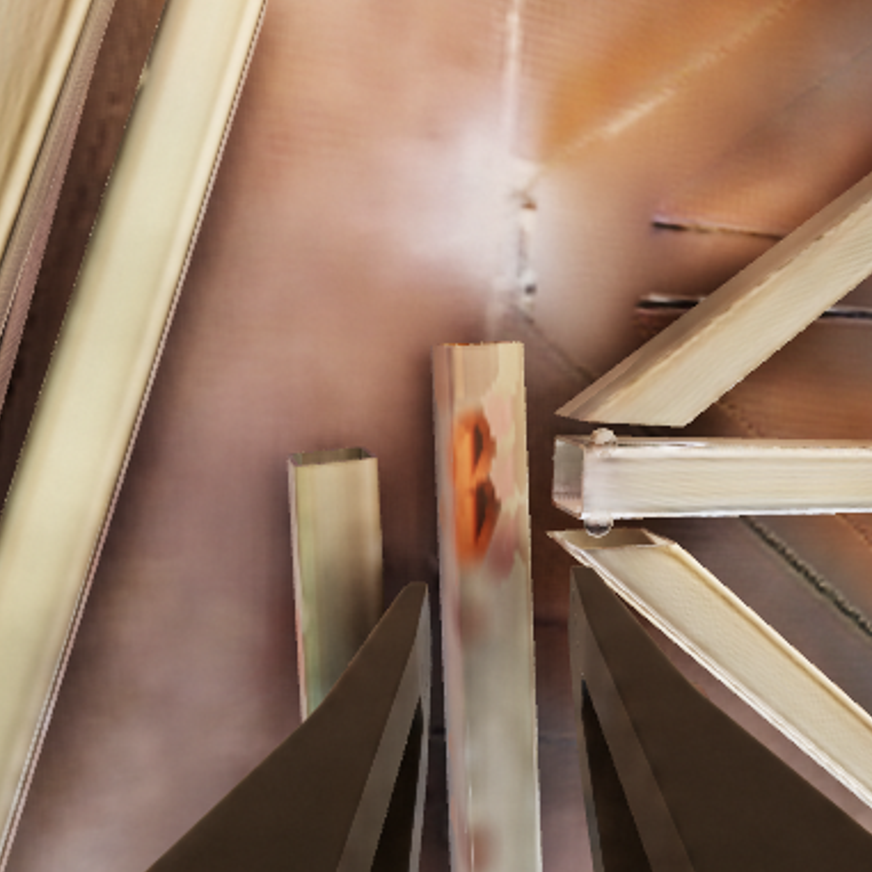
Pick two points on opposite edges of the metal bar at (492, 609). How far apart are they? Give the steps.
True span ≈ 1.5 cm
Endpoints: (442, 611), (533, 608)
Apparent span = √((533 - 442)² + (611 - 608)²) = 91 px
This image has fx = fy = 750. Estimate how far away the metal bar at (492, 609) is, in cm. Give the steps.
Distance from the camera = focal length · true span / apparent span = 750 · 1.5 / 91 = 12.4 cm
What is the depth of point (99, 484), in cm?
9.6
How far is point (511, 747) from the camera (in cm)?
11.5
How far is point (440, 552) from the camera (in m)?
0.122
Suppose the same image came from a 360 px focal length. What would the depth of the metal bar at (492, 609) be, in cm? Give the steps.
Distance from the camera = focal length · true span / apparent span = 360 · 1.5 / 91 = 5.9 cm
